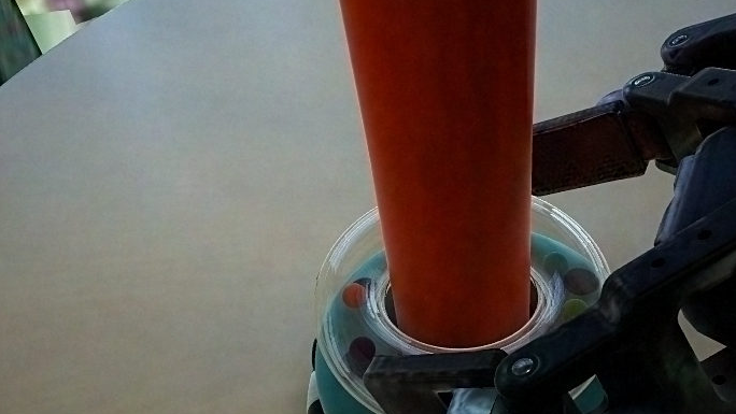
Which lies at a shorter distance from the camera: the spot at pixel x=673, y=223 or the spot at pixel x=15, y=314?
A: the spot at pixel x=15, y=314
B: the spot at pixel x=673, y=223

B

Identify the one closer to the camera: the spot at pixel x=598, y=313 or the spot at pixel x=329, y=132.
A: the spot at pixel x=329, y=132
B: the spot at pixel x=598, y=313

B

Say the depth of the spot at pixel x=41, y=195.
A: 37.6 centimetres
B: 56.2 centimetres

A

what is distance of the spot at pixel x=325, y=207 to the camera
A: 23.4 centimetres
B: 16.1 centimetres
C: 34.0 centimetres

C

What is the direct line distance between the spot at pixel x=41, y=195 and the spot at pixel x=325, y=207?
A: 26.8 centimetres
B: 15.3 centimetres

B

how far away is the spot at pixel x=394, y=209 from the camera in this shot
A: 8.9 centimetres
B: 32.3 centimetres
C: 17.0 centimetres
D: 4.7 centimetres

C

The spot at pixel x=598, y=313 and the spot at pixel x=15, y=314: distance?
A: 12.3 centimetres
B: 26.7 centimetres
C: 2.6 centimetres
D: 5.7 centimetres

B

